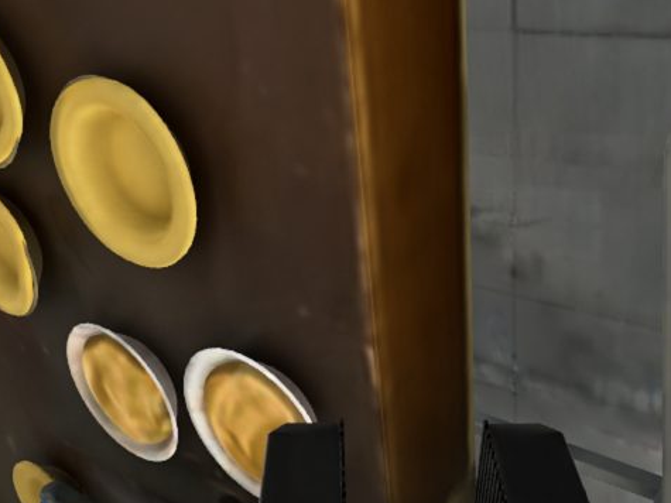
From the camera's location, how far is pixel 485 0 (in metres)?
1.051

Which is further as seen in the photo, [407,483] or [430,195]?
[407,483]

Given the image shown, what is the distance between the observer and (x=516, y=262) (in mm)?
1204

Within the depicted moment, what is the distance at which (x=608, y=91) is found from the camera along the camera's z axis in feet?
3.298

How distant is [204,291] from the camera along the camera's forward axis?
1.019ft

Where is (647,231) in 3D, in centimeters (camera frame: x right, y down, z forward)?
(42.2, -2.8, 105.6)

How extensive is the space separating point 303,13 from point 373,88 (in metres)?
0.030

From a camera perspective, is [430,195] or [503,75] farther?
[503,75]

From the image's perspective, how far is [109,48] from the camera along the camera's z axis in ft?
0.918

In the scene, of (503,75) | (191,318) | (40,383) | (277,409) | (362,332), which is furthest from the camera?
(503,75)

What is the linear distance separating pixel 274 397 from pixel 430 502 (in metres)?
0.090

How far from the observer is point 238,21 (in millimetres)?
237

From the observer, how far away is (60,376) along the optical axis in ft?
1.410

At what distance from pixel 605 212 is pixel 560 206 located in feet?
0.212

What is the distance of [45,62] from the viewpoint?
0.307 meters

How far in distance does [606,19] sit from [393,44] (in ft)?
2.728

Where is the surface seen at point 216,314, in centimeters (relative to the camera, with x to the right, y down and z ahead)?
(-4.8, 2.5, 31.2)
